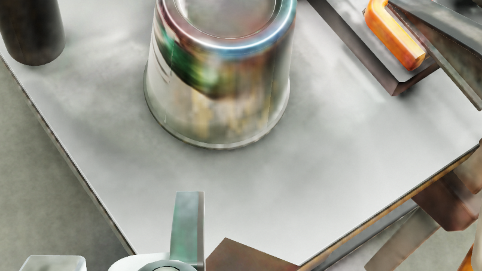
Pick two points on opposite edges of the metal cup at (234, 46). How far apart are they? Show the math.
Physical span ≈ 5.6 cm
Edges: (151, 33), (291, 55)
Span in the image = √((291 - 151)² + (55 - 33)²) = 142 px
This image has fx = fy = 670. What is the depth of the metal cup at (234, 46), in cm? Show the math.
Depth = focal length · physical span / span in the image = 670 · 5.6 / 142 = 26.4 cm
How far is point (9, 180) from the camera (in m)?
1.12
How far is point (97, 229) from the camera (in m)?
1.10
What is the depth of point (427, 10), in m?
0.30
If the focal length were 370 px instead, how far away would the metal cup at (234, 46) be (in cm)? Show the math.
Depth = focal length · physical span / span in the image = 370 · 5.6 / 142 = 14.6 cm
